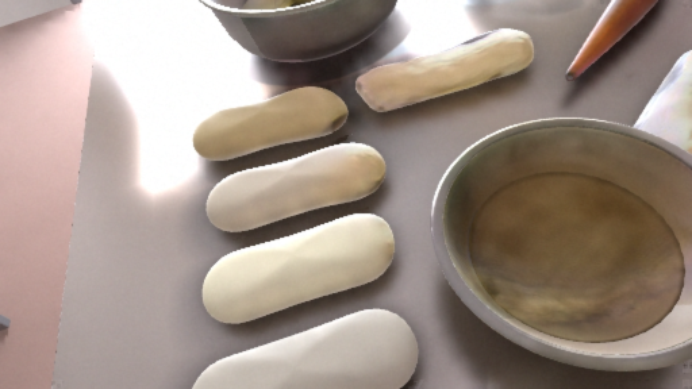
| measured depth of the brown tapered rolling pin at (x=611, y=33) | 0.388 m |
| measured depth of the surface at (x=669, y=249) | 0.269 m |
| measured depth of the cream dough log at (x=272, y=189) | 0.345 m |
